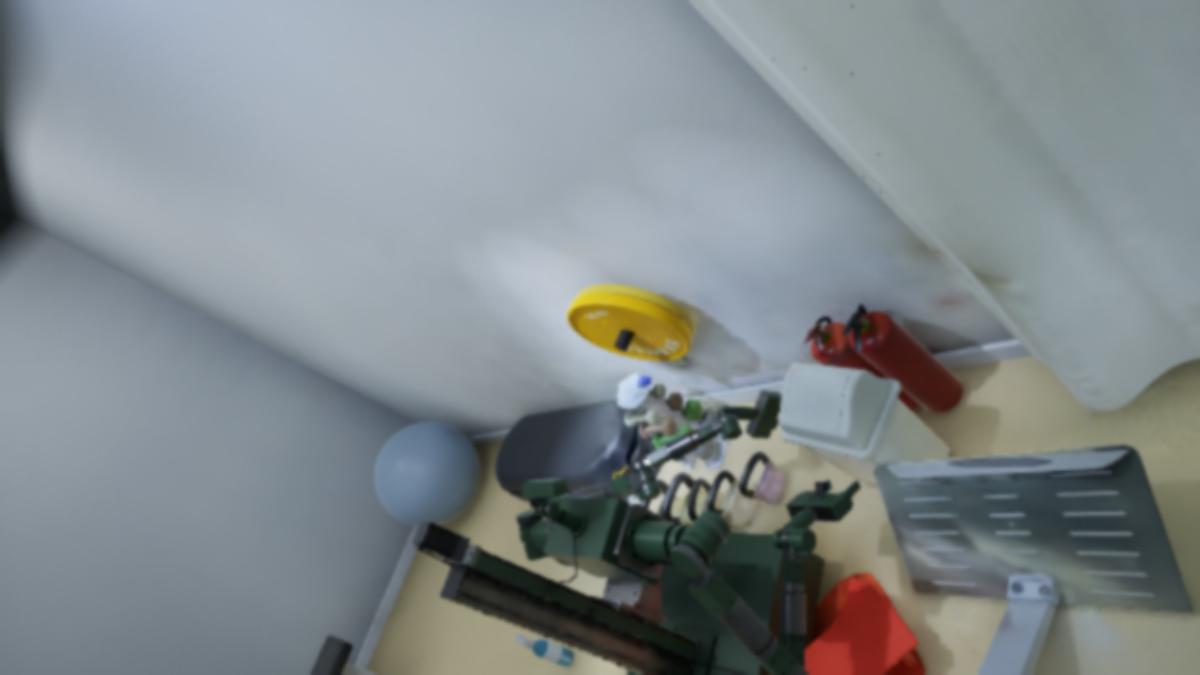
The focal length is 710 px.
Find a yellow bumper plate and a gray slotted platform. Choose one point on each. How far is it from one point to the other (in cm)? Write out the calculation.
Yellow bumper plate: pixel (610, 314), depth ≈ 233.4 cm
Gray slotted platform: pixel (1080, 525), depth ≈ 155.9 cm
Difference across the image ≈ 112.8 cm
Depth difference = 233.4 - 155.9 = 77.5 cm
Distance = √(difference across the image² + depth difference²) = √(112.8² + 77.5²) = 136.9 cm
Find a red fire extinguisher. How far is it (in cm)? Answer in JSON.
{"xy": [942, 389], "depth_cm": 205.5}
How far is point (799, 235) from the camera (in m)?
1.874
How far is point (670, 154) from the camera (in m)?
1.756
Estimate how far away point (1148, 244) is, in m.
1.414
